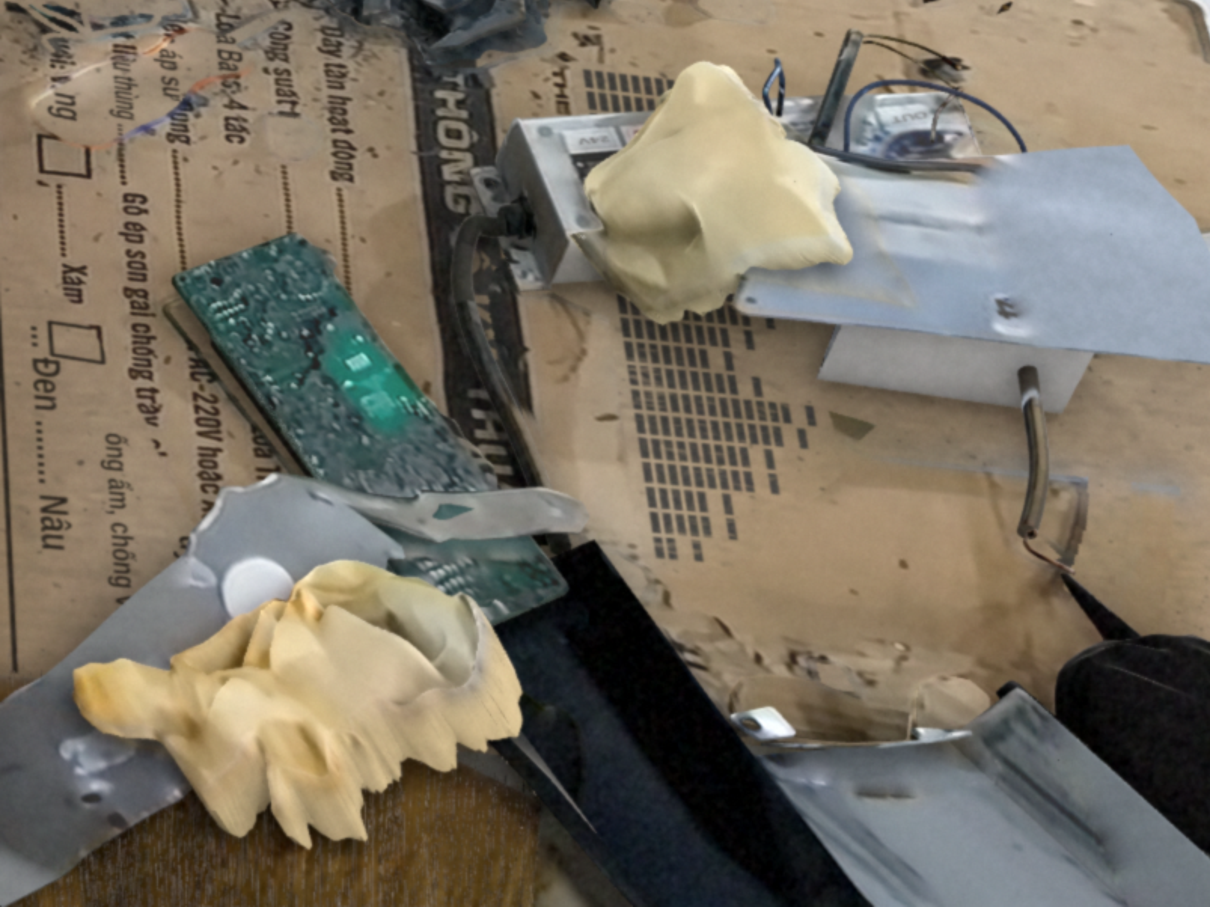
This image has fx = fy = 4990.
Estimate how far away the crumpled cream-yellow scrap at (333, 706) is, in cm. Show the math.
True size ≈ 14.2 cm
Edge pixels: (182, 771), (497, 638)
Size in pixels = √((497 − 182)² + (771 − 638)²) = 342 px
Depth = focal length × true size ÷ size in pixels = 4990 × 14.2 ÷ 342 = 207.2 cm
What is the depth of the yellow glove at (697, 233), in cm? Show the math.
True size ≈ 10.0 cm
Edge pixels: (628, 300), (793, 140)
Size in pixels = √((793 − 628)² + (300 − 140)²) = 230 px
Depth = focal length × true size ÷ size in pixels = 4990 × 10.0 ÷ 230 = 217.0 cm
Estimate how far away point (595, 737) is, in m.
2.02
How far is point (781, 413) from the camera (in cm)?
217.4
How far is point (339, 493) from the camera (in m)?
2.04
